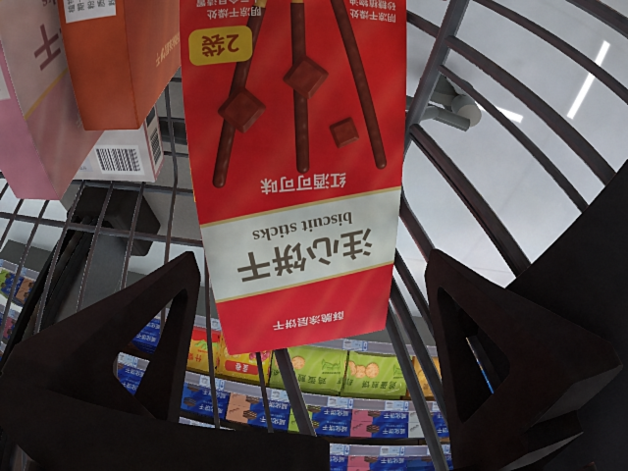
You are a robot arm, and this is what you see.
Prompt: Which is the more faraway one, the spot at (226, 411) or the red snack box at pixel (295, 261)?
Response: The spot at (226, 411)

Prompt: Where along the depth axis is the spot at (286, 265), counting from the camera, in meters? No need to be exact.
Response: 0.13 meters

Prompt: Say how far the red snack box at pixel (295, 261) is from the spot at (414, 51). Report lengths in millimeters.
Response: 532 millimeters

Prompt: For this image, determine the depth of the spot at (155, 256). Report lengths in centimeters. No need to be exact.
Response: 113 centimeters

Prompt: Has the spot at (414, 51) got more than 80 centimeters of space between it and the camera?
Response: Nope

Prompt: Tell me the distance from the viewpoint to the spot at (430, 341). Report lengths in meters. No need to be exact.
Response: 1.20 meters

